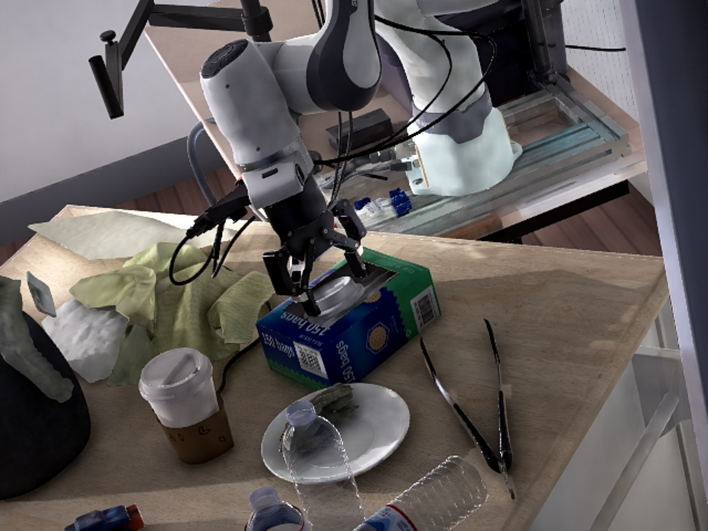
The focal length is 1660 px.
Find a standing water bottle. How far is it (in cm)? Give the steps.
Pixel: (328, 483)
Edges: (294, 484), (350, 466)
Size in the image = sqrt((350 - 294)**2 + (484 - 466)**2) = 59 px
Physical size ~ 6.3 cm
Distance = focal length * physical size / size in the image = 1660 * 6.3 / 59 = 177.3 cm
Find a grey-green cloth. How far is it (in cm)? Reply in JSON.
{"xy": [19, 357], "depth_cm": 199.5}
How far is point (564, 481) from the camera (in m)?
1.951
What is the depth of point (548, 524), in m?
1.922
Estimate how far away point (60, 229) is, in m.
2.600
